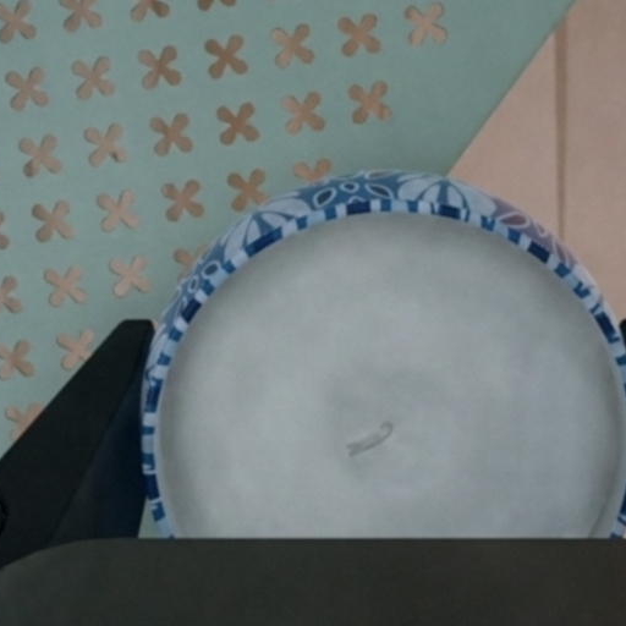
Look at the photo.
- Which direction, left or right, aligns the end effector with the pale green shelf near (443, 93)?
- right
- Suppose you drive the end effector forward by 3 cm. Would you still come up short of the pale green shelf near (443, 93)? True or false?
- true
